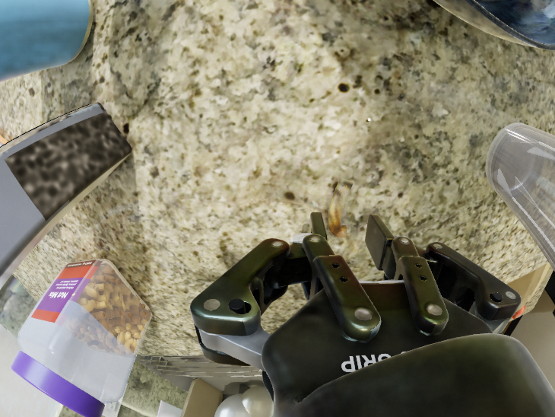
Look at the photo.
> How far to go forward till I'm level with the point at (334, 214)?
0.023 m more.
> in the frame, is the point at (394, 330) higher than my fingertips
No.
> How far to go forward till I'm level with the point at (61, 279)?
0.005 m more.
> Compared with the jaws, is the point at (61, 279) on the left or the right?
Should be left.
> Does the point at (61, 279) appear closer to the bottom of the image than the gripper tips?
Yes.
